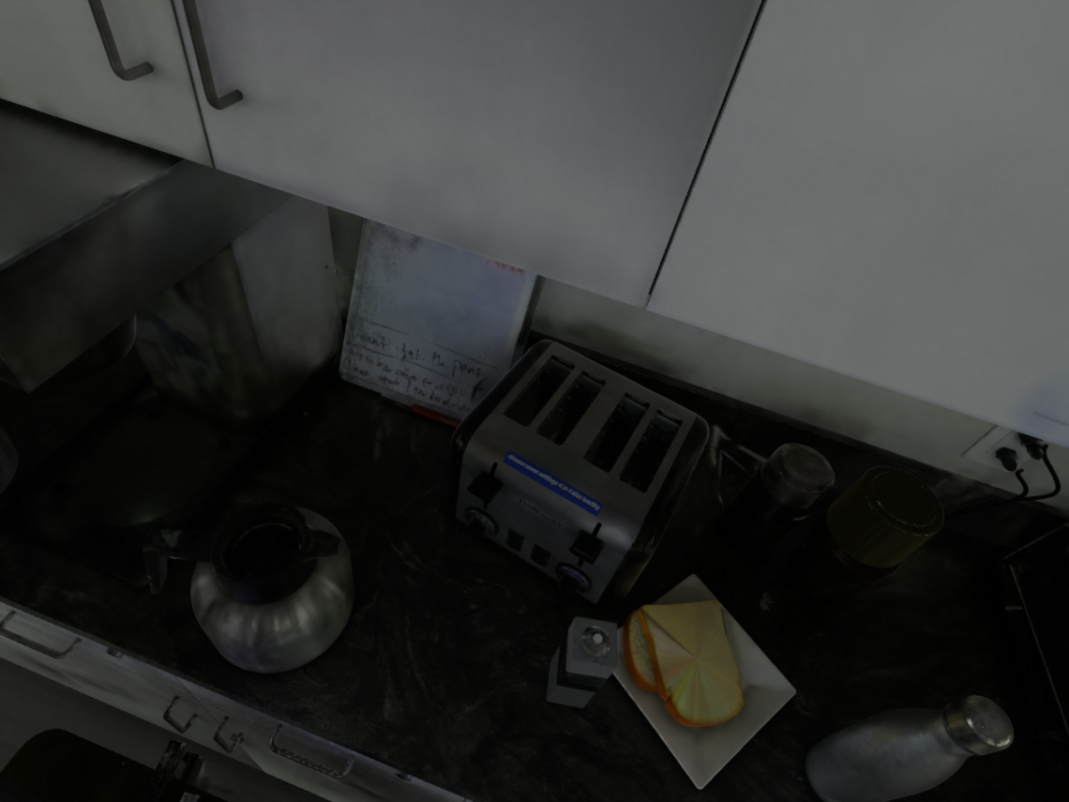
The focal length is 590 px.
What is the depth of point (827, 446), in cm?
92.4
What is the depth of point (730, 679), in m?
0.702
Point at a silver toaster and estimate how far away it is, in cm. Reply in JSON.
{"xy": [544, 497], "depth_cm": 68.4}
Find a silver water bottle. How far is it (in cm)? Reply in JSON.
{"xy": [853, 752], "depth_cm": 60.6}
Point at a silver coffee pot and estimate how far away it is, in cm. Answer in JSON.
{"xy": [255, 583], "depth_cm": 57.4}
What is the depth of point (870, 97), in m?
0.336
